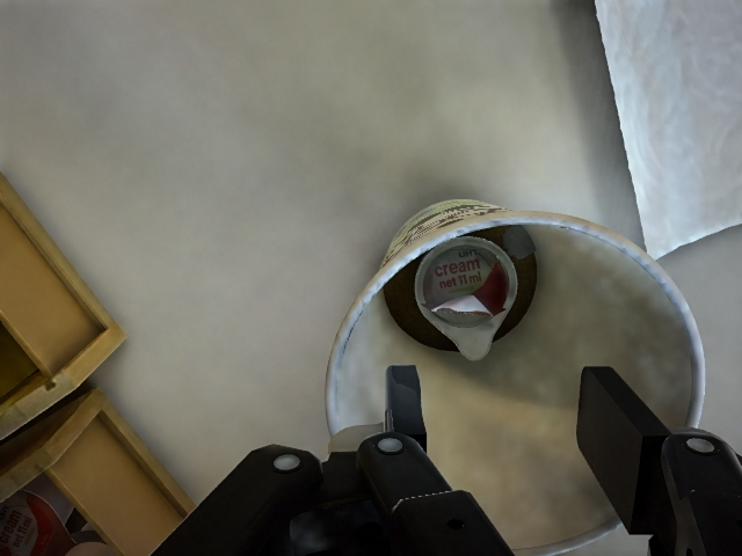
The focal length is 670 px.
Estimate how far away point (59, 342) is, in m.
0.235
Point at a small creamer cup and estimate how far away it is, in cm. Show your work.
Position in the image: (474, 266)
Endpoints: (441, 331), (487, 241)
Span in pixels = sqrt((487 - 441)^2 + (331 - 241)^2) = 101 px
Real span ≈ 3.6 cm
Depth = focal length * real span / span in pixels = 670 * 3.6 / 101 = 23.9 cm
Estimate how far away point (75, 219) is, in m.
0.260
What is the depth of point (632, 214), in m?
0.259
